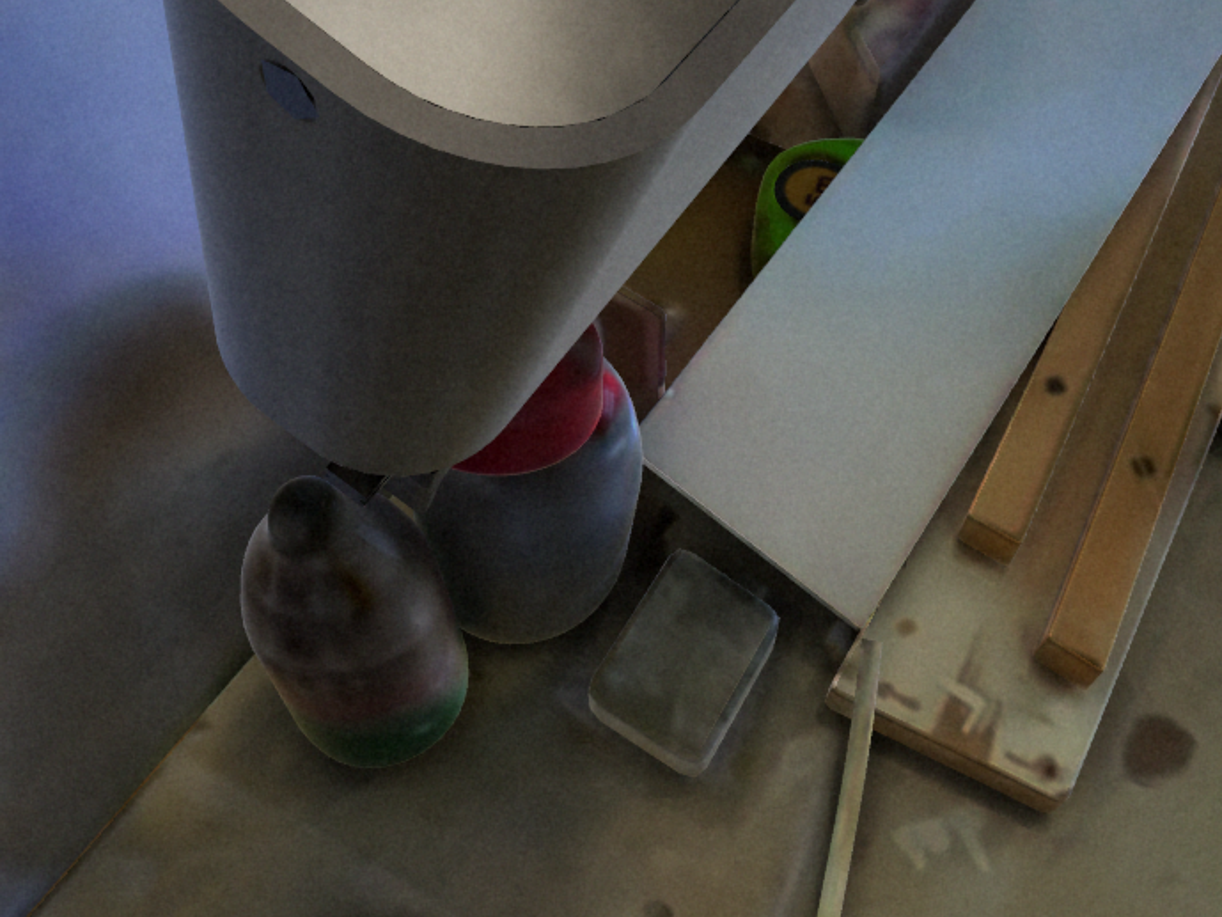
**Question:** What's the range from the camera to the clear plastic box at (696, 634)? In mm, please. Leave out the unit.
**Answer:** 348

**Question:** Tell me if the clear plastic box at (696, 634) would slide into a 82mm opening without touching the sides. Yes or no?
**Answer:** yes

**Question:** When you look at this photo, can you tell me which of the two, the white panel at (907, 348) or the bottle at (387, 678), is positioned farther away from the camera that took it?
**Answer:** white panel

